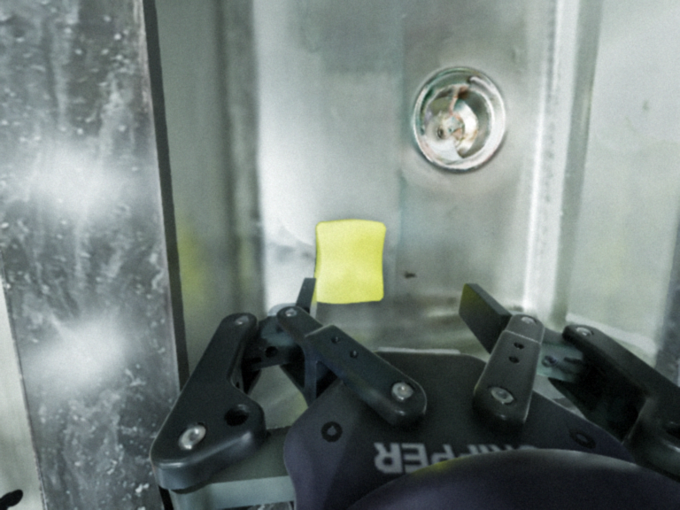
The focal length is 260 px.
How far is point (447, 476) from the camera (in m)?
0.03
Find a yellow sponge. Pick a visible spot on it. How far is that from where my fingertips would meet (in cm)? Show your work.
Where the fingertips would meet: pixel (385, 285), depth: about 16.8 cm
Yellow sponge: pixel (351, 282), depth: about 28.7 cm
Ahead = object depth - fingertip depth = 28.7 - 16.8 = 11.9 cm
Right of the fingertips: about -1.6 cm
Down from the fingertips: about 1.0 cm
Straight-line distance = sqrt(ahead^2 + right^2 + down^2) = sqrt(11.9^2 + (-1.6)^2 + 1.0^2) = 12.0 cm
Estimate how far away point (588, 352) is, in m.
0.10
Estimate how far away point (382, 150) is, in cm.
30.2
